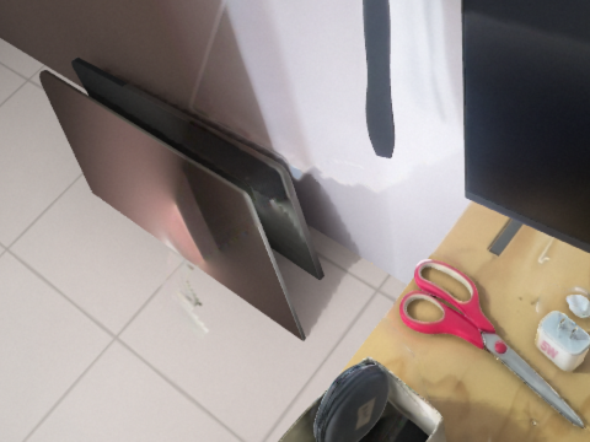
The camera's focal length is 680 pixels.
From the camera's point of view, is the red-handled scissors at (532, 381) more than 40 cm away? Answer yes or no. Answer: yes
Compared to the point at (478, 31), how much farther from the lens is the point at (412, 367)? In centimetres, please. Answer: 22.6 cm
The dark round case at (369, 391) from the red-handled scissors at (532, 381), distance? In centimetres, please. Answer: 18.0 cm
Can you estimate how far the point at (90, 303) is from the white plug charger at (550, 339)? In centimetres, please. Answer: 128.4 cm
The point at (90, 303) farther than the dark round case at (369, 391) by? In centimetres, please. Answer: 108.9 cm
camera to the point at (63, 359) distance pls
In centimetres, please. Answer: 162.9 cm
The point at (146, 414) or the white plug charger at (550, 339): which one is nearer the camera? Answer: the white plug charger at (550, 339)
